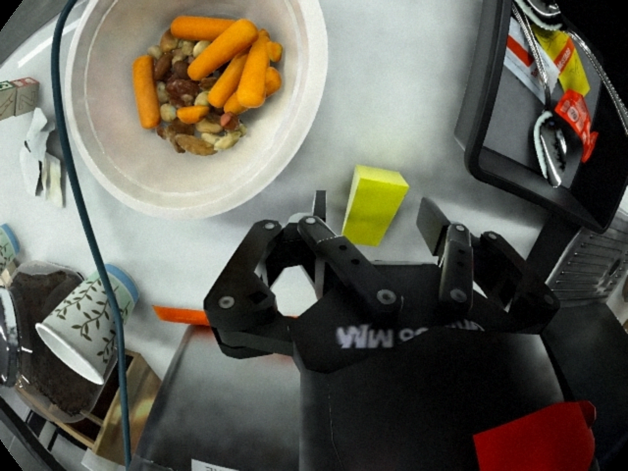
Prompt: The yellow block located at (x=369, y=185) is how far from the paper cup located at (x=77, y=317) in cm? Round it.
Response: Around 27 cm.

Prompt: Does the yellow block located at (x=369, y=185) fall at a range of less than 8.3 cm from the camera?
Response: No.

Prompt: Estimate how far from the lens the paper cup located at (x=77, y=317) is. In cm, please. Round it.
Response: The camera is 15 cm from the paper cup located at (x=77, y=317).

